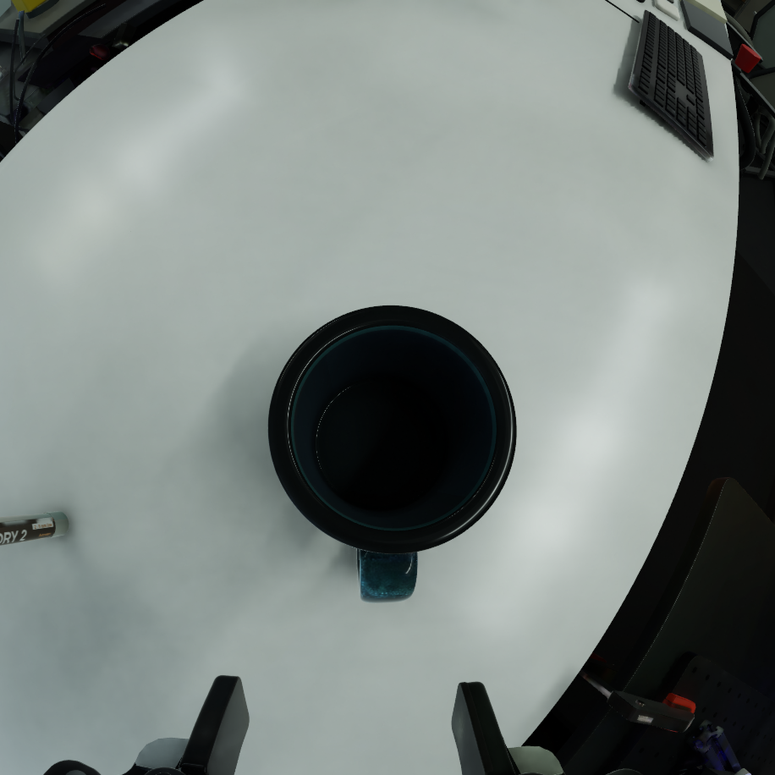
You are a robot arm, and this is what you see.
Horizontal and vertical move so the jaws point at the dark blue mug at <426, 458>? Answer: Right: 4.1 centimeters, then up: 4.3 centimeters
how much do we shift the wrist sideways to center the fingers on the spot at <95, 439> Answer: Left: 18.3 centimeters
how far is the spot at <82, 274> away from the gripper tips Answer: About 33.7 centimeters
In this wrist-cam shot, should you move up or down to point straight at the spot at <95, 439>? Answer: Up
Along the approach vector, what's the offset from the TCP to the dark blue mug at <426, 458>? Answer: About 14.3 centimeters
